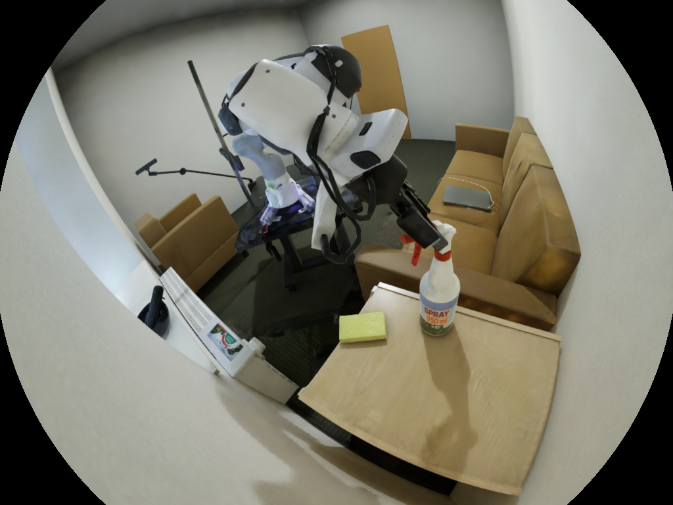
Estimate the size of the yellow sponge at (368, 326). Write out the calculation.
True span ≈ 11.6 cm
Edges: (339, 329), (385, 325)
Span in pixels = sqrt((385 - 339)^2 + (329 - 325)^2) = 46 px
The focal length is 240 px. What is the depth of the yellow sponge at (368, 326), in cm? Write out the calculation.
Distance from the camera = focal length * true span / span in pixels = 240 * 11.6 / 46 = 60.5 cm
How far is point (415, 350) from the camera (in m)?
0.497
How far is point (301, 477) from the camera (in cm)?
24.4
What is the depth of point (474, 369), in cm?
41.6
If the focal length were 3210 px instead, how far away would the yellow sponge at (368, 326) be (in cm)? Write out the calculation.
Distance from the camera = focal length * true span / span in pixels = 3210 * 11.6 / 46 = 809.5 cm
